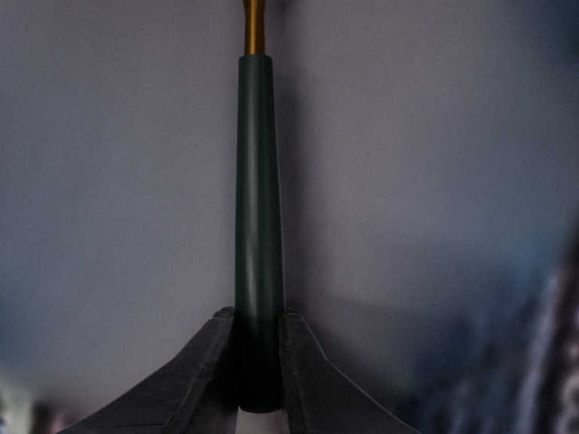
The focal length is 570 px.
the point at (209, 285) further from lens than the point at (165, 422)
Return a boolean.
True
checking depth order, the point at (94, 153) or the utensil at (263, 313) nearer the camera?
The utensil at (263, 313) is closest.
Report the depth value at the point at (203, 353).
Roughly 10.7 centimetres from the viewpoint.
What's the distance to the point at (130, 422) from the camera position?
Looks like 7.9 centimetres.
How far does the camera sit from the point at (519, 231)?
Roughly 15.8 centimetres from the viewpoint.
